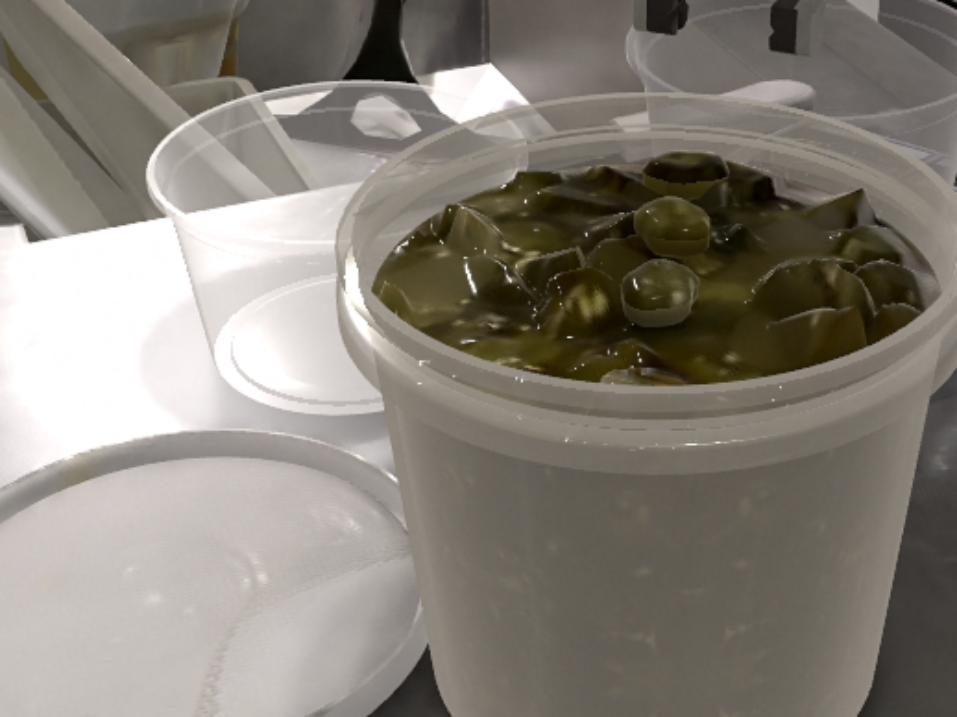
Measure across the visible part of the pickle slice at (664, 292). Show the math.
True span: about 2.4 cm
Endpoints: (620, 292), (697, 292)
Span in pixels = 697 - 620 = 77 px
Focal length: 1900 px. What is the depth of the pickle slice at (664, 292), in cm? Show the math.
Distance = focal length * true span / span in pixels = 1900 * 2.4 / 77 = 59.2 cm
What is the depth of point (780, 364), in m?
0.56
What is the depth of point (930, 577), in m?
0.71
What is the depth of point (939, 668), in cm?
66.3
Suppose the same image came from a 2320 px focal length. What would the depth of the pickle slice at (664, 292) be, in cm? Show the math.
Distance = focal length * true span / span in pixels = 2320 * 2.4 / 77 = 72.3 cm
